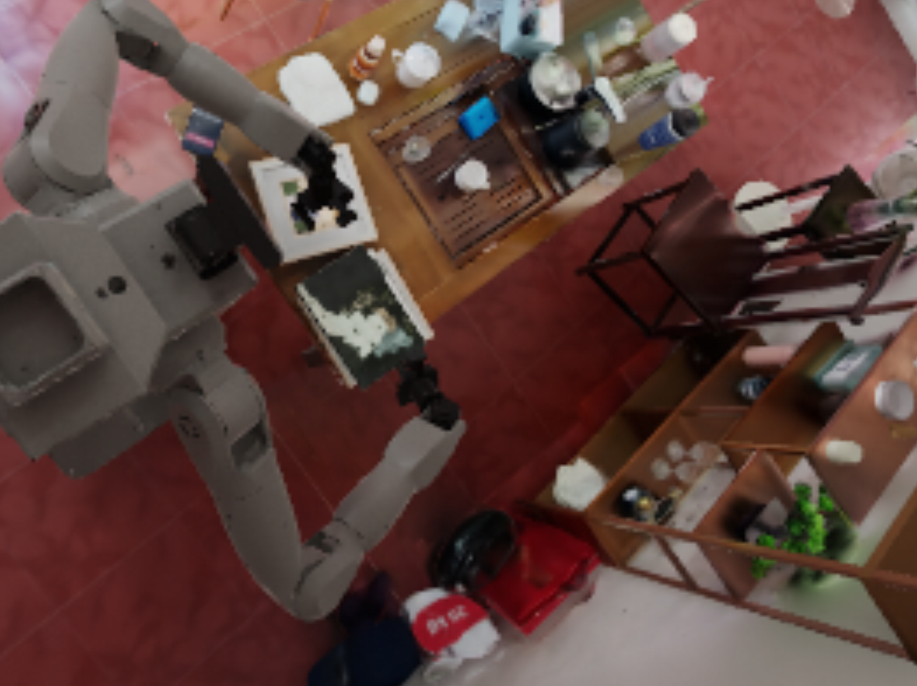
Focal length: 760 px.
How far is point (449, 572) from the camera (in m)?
2.492
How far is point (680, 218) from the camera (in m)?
2.706
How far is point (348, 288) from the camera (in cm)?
182.4
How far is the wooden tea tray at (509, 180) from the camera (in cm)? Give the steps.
Real span ≈ 35.8 cm
Edge pixels: (437, 125), (505, 234)
Span in pixels = √((505 − 437)² + (234 − 125)²) = 128 px
Depth = focal length × real span ÷ span in pixels = 760 × 35.8 ÷ 128 = 212.6 cm
